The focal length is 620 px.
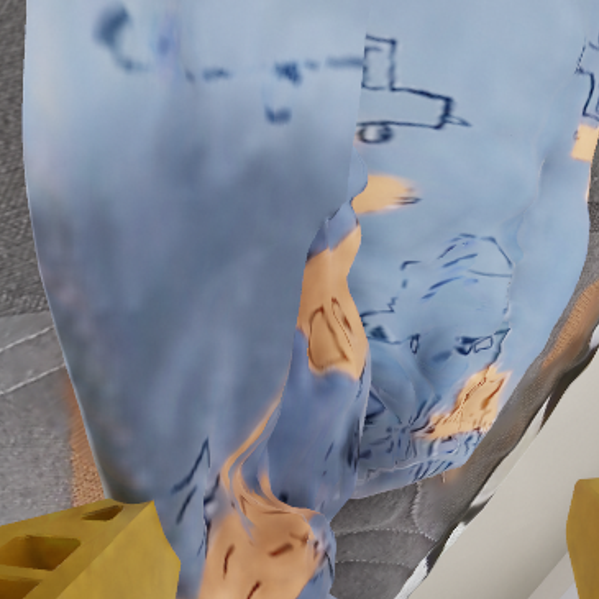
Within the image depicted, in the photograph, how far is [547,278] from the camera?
0.272 m

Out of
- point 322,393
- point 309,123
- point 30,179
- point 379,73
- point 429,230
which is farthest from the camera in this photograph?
point 429,230

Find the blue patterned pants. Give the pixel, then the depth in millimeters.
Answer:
(258, 310), 113 millimeters

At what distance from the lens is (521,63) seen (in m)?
0.216

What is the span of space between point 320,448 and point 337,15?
0.456ft

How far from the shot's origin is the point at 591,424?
1230 mm

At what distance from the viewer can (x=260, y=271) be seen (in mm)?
108

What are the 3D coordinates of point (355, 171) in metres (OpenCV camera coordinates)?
(0.018, -0.042, 0.200)

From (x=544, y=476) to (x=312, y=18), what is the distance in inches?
52.85

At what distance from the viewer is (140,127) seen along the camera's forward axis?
75mm

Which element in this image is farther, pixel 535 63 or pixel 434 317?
pixel 434 317

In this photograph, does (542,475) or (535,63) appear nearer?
(535,63)

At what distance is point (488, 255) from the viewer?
0.249m

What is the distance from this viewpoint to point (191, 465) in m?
0.100

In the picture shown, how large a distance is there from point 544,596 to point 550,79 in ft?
5.287

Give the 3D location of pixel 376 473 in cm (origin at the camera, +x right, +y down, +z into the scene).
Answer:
(3.5, 8.0, 27.2)

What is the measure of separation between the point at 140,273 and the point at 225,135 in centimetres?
2.5

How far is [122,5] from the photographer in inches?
2.68
